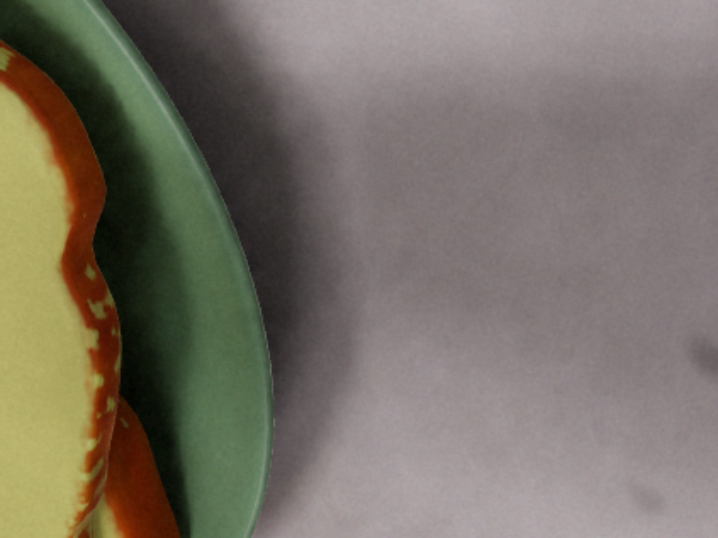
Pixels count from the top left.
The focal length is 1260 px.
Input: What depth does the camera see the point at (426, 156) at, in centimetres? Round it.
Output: 19
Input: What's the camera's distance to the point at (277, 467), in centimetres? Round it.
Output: 24
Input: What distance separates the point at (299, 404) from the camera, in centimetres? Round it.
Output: 23
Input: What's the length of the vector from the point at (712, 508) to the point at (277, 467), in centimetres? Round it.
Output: 8
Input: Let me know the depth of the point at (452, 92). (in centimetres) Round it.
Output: 18
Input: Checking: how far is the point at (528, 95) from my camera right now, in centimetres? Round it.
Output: 18
